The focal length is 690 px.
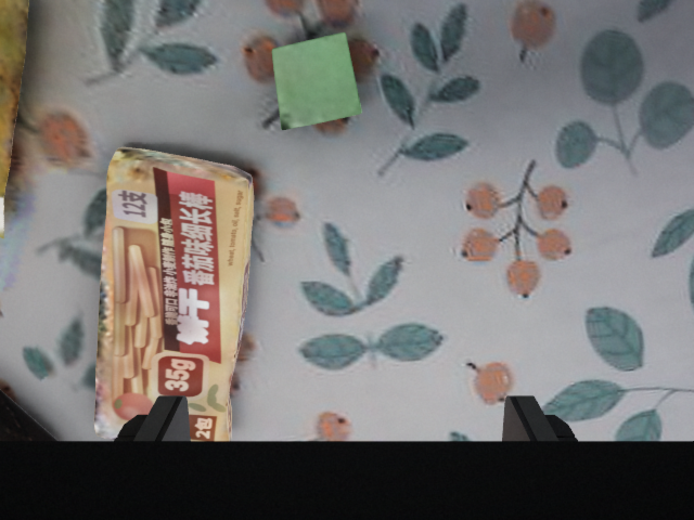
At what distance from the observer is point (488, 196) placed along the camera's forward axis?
1.180 ft

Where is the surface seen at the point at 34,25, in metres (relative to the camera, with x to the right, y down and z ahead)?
(-0.152, -0.114, 0.334)

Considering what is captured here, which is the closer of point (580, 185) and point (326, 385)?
point (580, 185)

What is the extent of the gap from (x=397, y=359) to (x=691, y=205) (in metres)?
0.18

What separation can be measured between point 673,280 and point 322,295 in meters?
0.19

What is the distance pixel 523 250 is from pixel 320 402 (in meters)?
0.14

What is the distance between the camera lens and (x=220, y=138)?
350 millimetres

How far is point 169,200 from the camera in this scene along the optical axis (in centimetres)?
33.7

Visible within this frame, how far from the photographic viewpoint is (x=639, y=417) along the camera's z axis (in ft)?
1.31

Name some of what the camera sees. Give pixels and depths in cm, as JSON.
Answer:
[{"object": "green cube", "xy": [325, 69], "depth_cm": 30.5}, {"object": "yellow snack box", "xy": [142, 352], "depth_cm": 35.8}]

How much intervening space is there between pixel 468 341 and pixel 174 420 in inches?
9.48

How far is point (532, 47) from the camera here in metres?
0.34

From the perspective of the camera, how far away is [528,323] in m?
0.38

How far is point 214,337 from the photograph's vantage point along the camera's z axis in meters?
0.36

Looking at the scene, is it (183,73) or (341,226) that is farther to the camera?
(341,226)

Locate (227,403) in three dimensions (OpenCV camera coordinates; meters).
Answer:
(-0.065, 0.078, 0.370)

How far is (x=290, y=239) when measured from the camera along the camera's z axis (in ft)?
1.20
